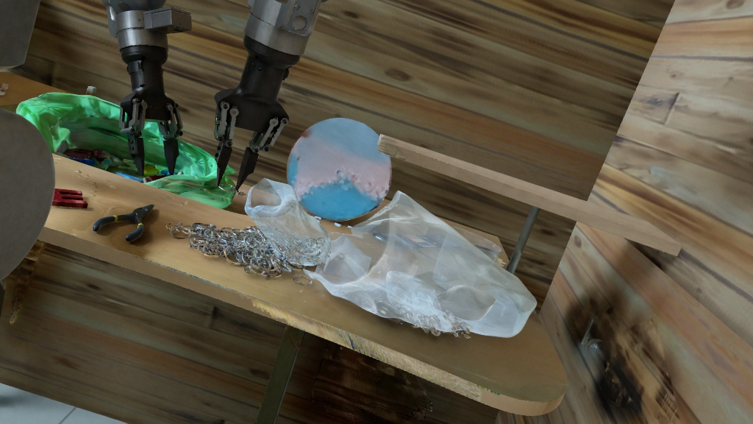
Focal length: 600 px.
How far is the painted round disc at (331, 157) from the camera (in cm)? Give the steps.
Physical size ≈ 17.2 cm
Edge pixels: (314, 124), (363, 215)
Size in pixels = sqrt((363 - 314)^2 + (215 - 124)^2) = 103 px
Depth = focal length * physical size / size in pixels = 600 * 17.2 / 103 = 100.2 cm
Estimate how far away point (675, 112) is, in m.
1.01
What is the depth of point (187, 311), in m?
1.38
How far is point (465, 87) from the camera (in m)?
1.23
